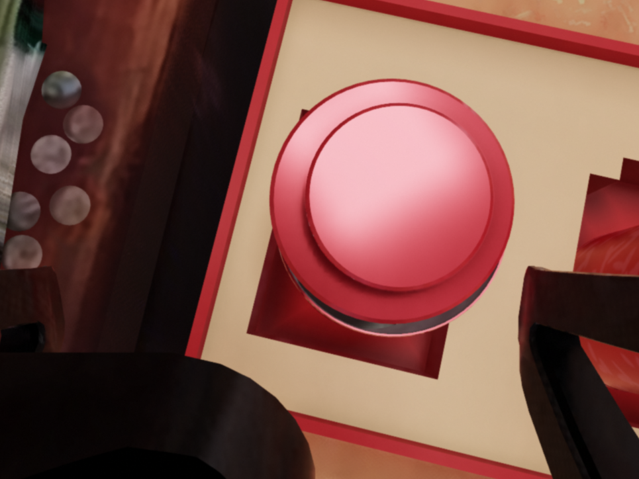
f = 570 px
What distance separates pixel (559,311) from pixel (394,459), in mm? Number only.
275

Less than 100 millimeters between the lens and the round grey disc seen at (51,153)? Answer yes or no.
No.

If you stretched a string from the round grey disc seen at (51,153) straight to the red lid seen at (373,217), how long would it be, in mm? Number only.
234

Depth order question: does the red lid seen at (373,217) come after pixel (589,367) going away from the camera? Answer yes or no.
Yes.

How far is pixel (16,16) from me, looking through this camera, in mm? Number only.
334

